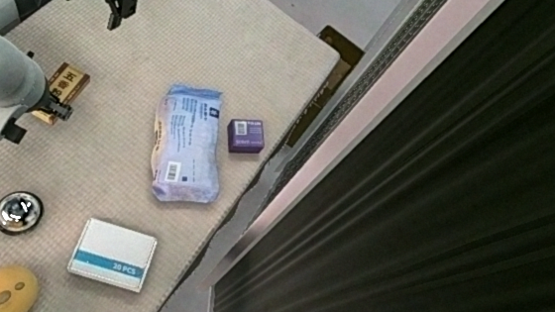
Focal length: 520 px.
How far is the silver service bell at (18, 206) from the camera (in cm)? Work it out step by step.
Actual span ~ 8.0 cm
Edges: (18, 191), (18, 236)
Apparent span = 236 - 191 = 45 px
Depth = focal length * actual span / apparent span = 520 * 8.0 / 45 = 92.4 cm
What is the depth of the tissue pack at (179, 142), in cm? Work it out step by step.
Actual span ~ 12.3 cm
Edges: (154, 142), (217, 144)
Apparent span = sqrt((217 - 154)**2 + (144 - 142)**2) = 63 px
Depth = focal length * actual span / apparent span = 520 * 12.3 / 63 = 101.5 cm
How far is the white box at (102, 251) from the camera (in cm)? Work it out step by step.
Actual span ~ 12.9 cm
Edges: (77, 243), (148, 266)
Apparent span = sqrt((148 - 77)**2 + (266 - 243)**2) = 75 px
Depth = focal length * actual span / apparent span = 520 * 12.9 / 75 = 89.4 cm
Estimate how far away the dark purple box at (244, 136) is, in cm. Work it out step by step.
Actual span ~ 7.6 cm
Edges: (227, 136), (263, 136)
Apparent span = 263 - 227 = 36 px
Depth = focal length * actual span / apparent span = 520 * 7.6 / 36 = 109.8 cm
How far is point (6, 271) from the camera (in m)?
0.826
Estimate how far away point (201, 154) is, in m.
1.023
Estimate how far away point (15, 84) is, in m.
0.684
